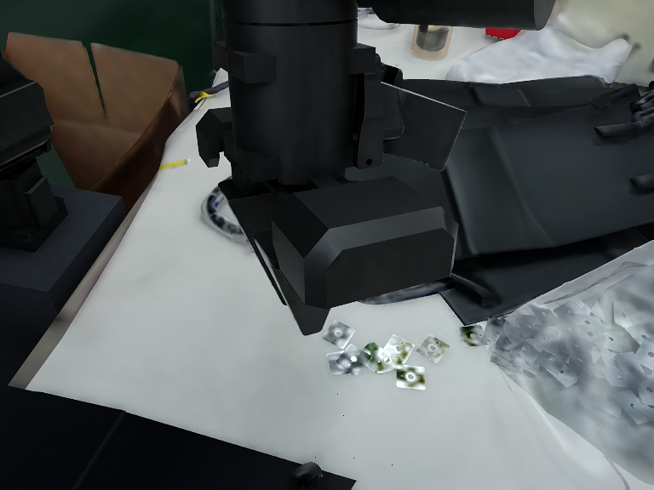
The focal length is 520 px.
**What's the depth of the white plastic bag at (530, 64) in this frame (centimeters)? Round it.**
77 cm

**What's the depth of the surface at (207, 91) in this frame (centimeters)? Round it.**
71 cm

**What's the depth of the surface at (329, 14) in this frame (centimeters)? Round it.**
20 cm

